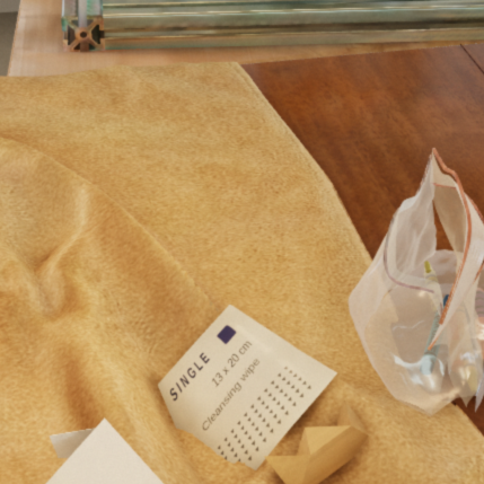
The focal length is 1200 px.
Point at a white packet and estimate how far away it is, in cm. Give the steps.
Position in the image: (242, 385)
Edge pixels: (197, 438), (281, 338)
Span in the image = √((281 - 197)² + (438 - 338)²) = 131 px
True span ≈ 7.4 cm
Depth = focal length · true span / span in the image = 1200 · 7.4 / 131 = 67.8 cm
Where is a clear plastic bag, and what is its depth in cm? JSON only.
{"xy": [419, 341], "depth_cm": 65.3}
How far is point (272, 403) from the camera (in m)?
0.650
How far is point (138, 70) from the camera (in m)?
0.973
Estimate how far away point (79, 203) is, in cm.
77.4
